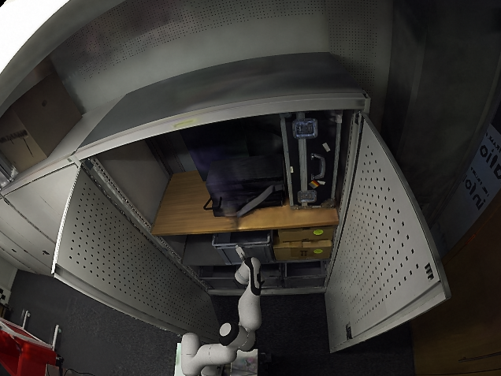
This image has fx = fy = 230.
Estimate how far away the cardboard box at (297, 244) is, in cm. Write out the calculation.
Actual size ≈ 41.0 cm
Edge pixels: (273, 244), (332, 244)
Size in the image = 332 - 273 = 59 px
Depth = focal length * actual size / size in the image = 230 * 41.0 / 59 = 159.8 cm
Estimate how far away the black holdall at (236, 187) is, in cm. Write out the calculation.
Actual size ≈ 47.9 cm
Edge pixels: (208, 191), (284, 182)
Size in the image = sqrt((284 - 208)^2 + (191 - 182)^2) = 77 px
Depth = focal length * actual size / size in the image = 230 * 47.9 / 77 = 143.1 cm
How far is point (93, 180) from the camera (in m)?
0.968
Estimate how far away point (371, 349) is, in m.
1.795
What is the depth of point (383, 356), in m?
1.723
